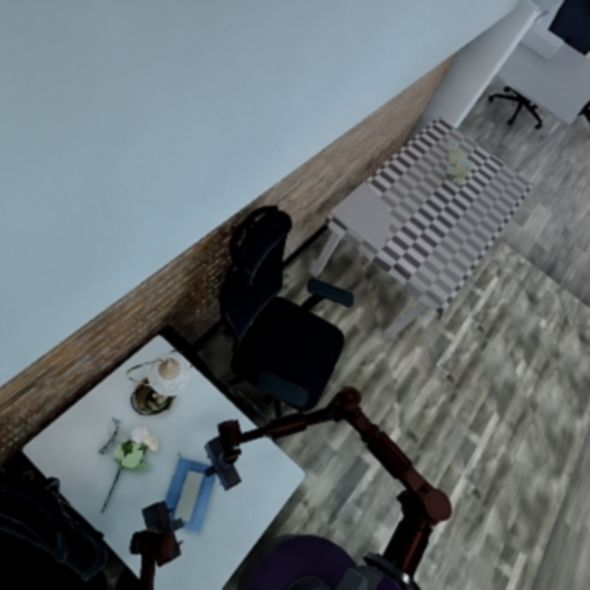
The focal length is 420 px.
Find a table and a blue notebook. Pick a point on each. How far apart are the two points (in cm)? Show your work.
Table: at (437, 251), depth ~ 235.7 cm
Blue notebook: at (174, 493), depth ~ 145.9 cm
Gap in the image plane ~ 154.1 cm
Depth gap = 235.7 - 145.9 = 89.8 cm
Straight-line distance = sqrt(gap in the image plane**2 + depth gap**2) = sqrt(154.1**2 + 89.8**2) = 178.4 cm
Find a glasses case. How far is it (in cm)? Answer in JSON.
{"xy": [192, 492], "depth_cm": 145.0}
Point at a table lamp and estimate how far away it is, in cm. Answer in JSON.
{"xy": [151, 394], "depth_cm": 158.3}
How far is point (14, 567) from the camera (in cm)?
150.9
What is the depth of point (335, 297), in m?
2.116
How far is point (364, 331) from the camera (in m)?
2.824
